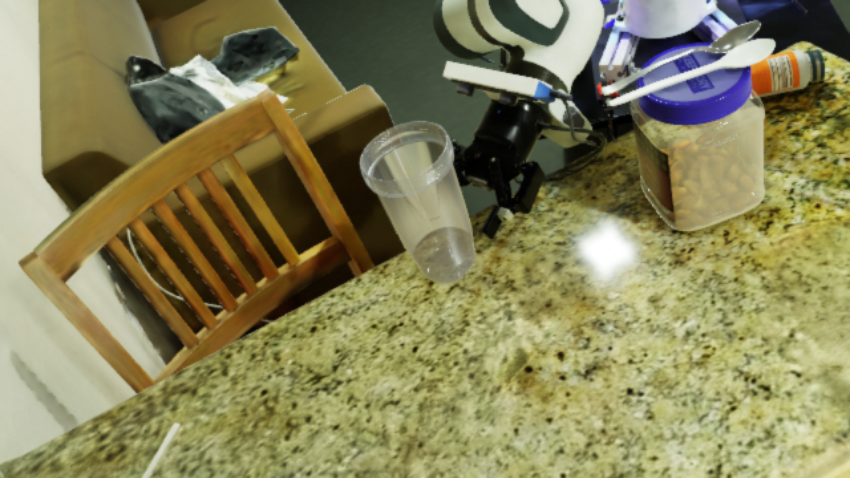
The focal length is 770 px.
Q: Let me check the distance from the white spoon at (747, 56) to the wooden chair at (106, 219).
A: 928 millimetres
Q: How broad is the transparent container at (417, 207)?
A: 86 millimetres
